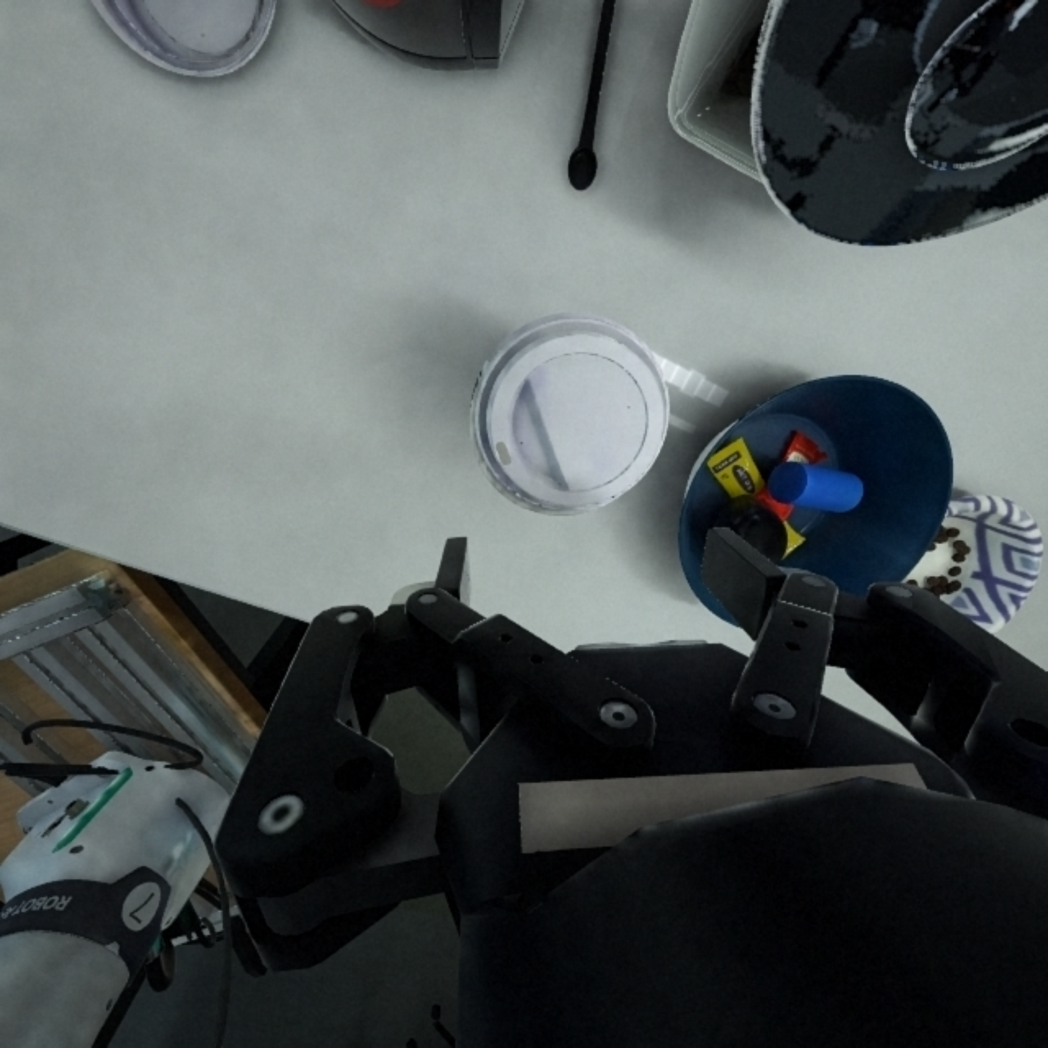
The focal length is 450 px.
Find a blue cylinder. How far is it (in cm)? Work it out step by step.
Position in the image: (803, 480)
Edges: (768, 479), (862, 494)
Size in pixels = sqrt((862 - 768)**2 + (494 - 479)**2) = 95 px
Real size ~ 6.6 cm
Distance = focal length * real size / size in pixels = 450 * 6.6 / 95 = 31.3 cm
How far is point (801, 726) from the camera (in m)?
0.068
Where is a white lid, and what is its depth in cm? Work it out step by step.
Position in the image: (595, 434)
Edges: (567, 312), (576, 509)
Size in pixels = sqrt((576 - 567)**2 + (509 - 312)**2) = 197 px
Real size ~ 8.4 cm
Distance = focal length * real size / size in pixels = 450 * 8.4 / 197 = 19.2 cm
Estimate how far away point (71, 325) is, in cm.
28.0
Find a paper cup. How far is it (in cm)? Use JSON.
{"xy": [564, 513], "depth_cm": 22.3}
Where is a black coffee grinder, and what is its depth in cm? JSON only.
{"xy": [485, 28], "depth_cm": 20.8}
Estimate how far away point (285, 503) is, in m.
0.331
